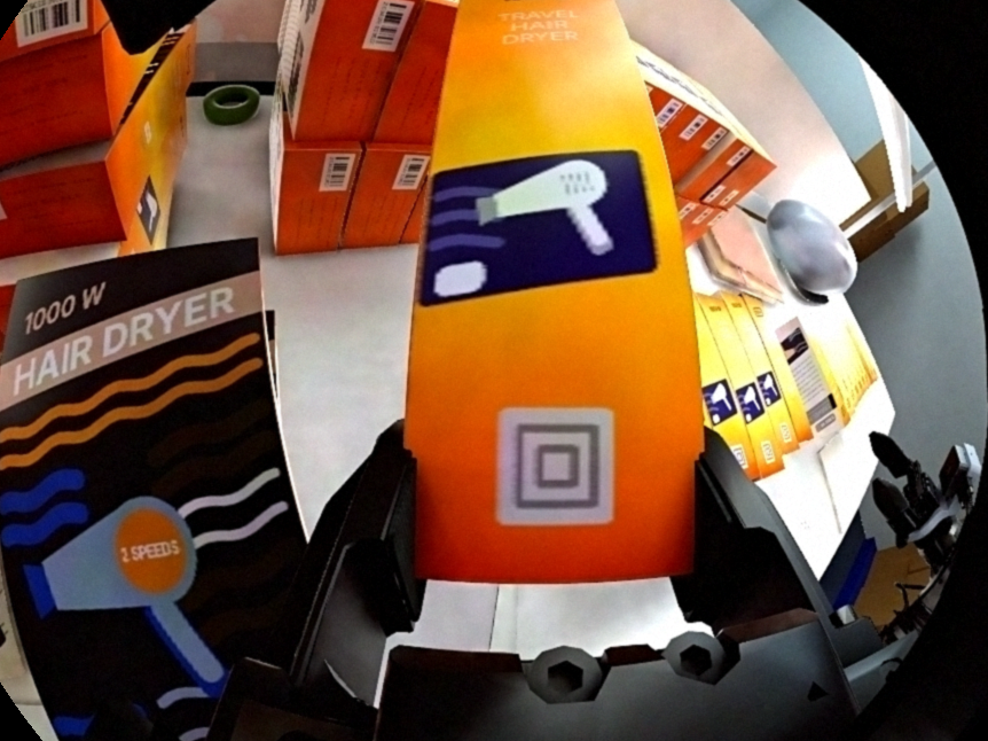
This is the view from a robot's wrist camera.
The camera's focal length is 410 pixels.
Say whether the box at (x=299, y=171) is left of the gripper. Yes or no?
Yes.
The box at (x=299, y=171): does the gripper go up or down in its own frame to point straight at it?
Up.
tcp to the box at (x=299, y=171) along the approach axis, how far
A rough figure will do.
18 centimeters.
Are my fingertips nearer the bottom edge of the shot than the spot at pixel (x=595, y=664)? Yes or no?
No.
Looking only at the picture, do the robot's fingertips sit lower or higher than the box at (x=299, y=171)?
Lower.
